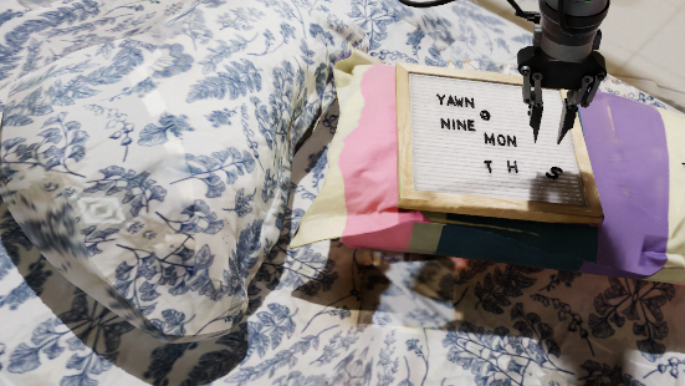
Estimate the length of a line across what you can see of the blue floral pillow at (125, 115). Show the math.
Physical span ≈ 31.9 cm
Opposite edges: (32, 72), (289, 192)
Apparent span = √((289 - 32)² + (192 - 72)²) = 284 px
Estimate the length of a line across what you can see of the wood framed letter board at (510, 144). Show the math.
Physical span ≈ 23.0 cm
Opposite edges: (395, 134), (587, 152)
Apparent span = √((587 - 395)² + (152 - 134)²) = 193 px
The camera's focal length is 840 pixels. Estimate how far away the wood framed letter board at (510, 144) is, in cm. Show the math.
Depth = focal length · physical span / apparent span = 840 · 23.0 / 193 = 100.1 cm
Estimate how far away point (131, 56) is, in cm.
95.9
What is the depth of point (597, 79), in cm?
87.5
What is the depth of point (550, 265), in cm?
99.2
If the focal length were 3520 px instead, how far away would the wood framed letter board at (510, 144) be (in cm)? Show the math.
Depth = focal length · physical span / apparent span = 3520 · 23.0 / 193 = 419.5 cm
